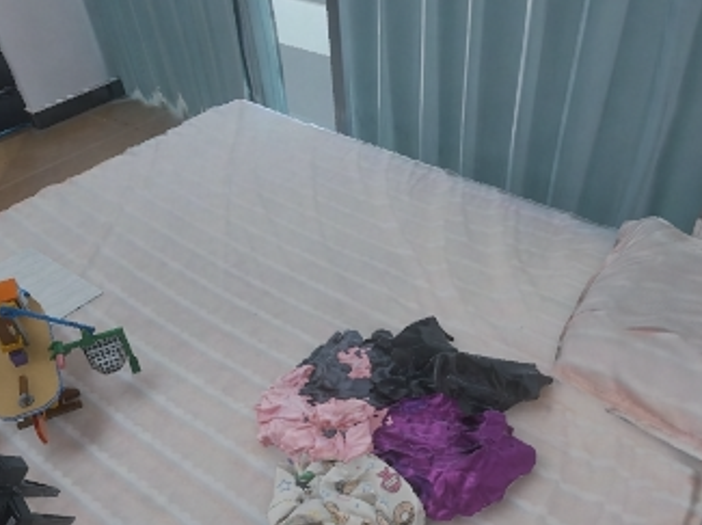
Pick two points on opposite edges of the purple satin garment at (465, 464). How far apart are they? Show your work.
Actual span ~ 26.3 cm
Opposite edges: (405, 397), (500, 503)
Apparent span = sqrt((500 - 405)**2 + (503 - 397)**2) = 142 px
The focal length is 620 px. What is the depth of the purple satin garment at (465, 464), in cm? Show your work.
Depth = focal length * actual span / apparent span = 620 * 26.3 / 142 = 114.8 cm
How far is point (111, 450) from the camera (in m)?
1.210
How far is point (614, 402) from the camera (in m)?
1.247
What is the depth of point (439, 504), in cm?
106.9
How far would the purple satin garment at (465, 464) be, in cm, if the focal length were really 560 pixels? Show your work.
Depth = focal length * actual span / apparent span = 560 * 26.3 / 142 = 103.7 cm
